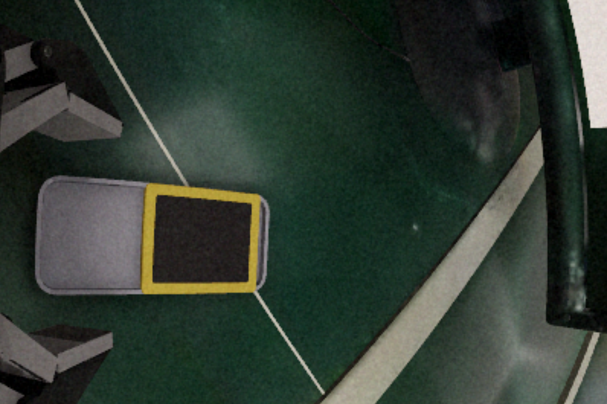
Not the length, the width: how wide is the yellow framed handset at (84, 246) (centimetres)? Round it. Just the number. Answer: 5
